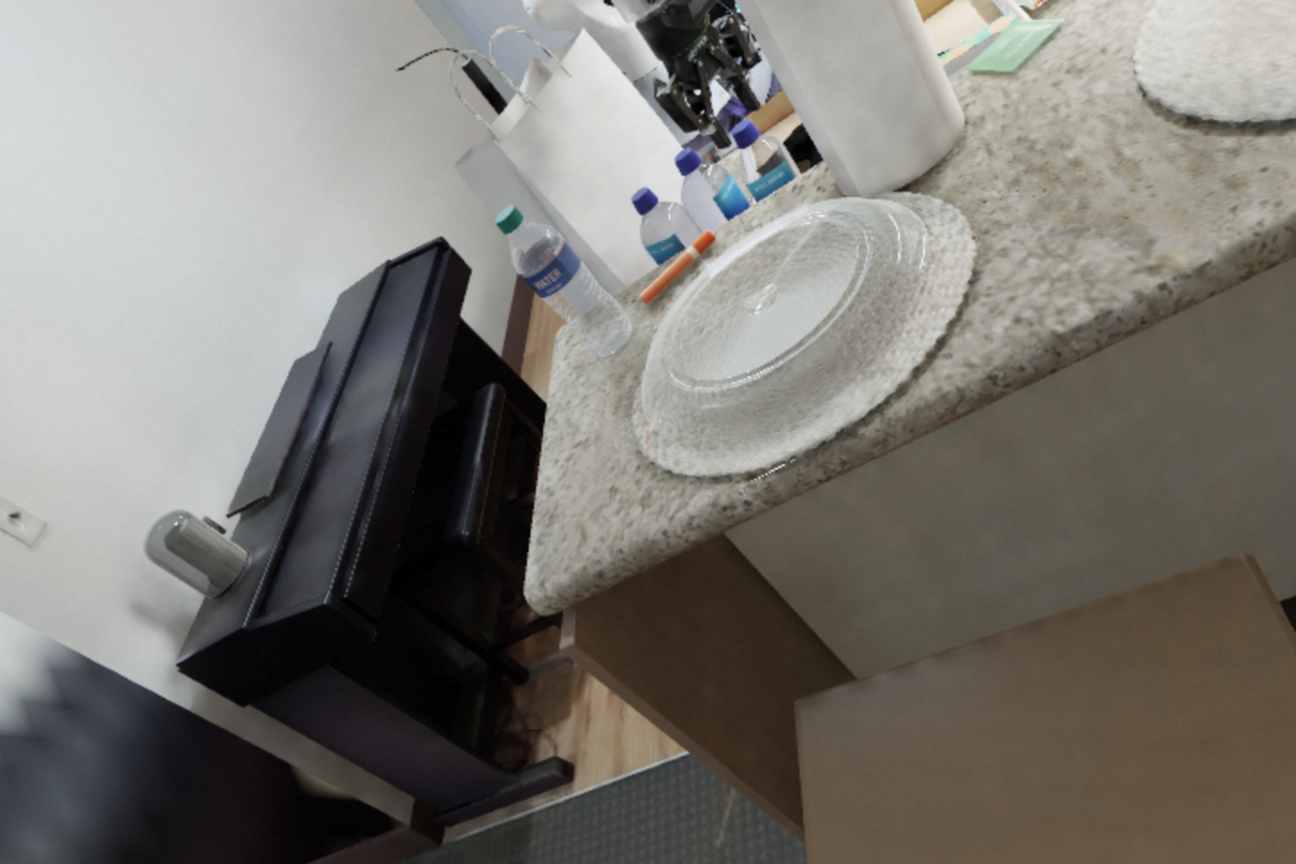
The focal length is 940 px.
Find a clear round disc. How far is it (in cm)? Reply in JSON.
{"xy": [775, 316], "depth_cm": 91.7}
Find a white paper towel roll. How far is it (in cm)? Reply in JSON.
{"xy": [868, 124], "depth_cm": 92.8}
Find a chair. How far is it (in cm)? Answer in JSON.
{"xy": [1149, 748], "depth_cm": 81.3}
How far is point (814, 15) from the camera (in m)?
0.86
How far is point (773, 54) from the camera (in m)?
0.91
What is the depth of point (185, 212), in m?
2.47
